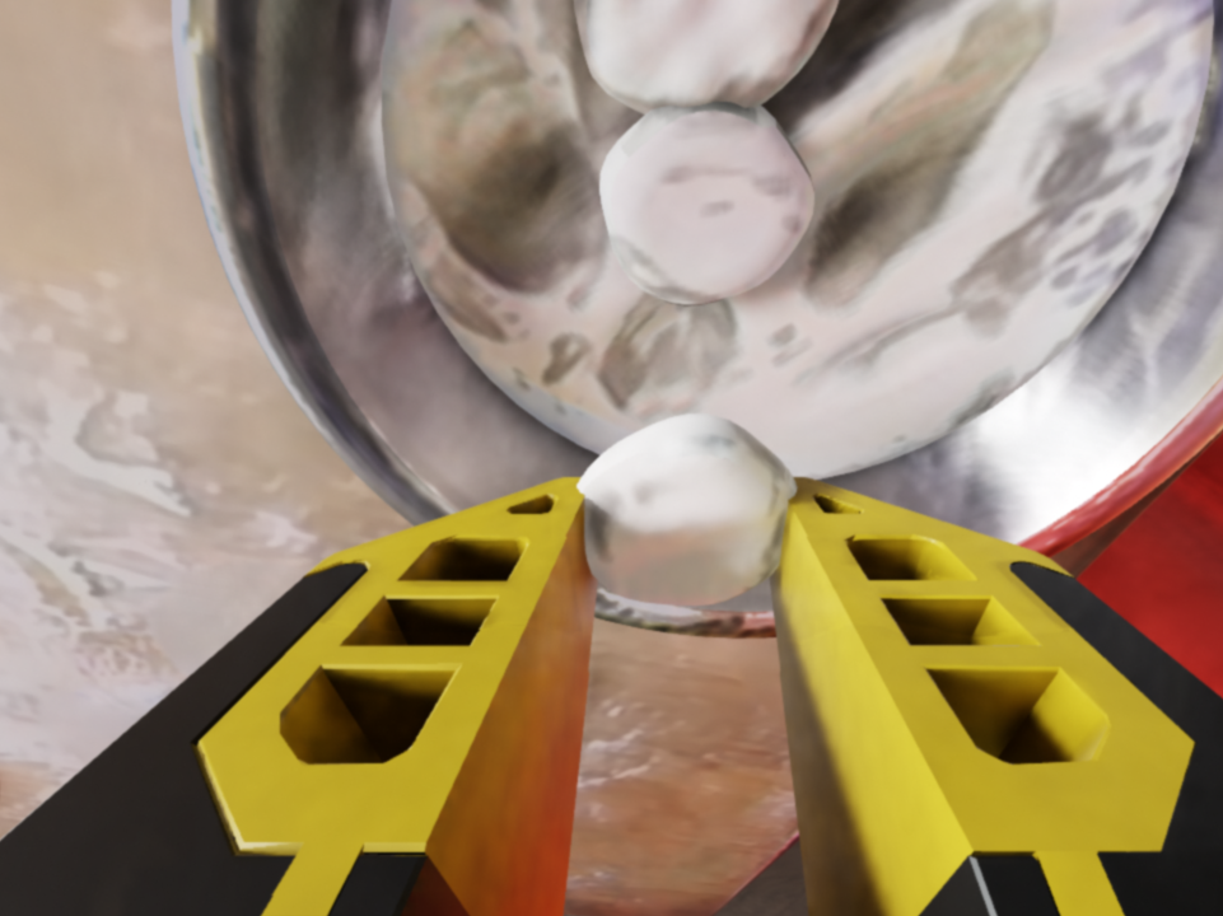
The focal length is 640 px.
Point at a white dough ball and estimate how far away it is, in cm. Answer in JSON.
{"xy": [724, 177], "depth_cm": 8.8}
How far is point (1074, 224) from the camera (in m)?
0.100
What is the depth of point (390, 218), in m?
0.097
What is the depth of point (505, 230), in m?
0.100
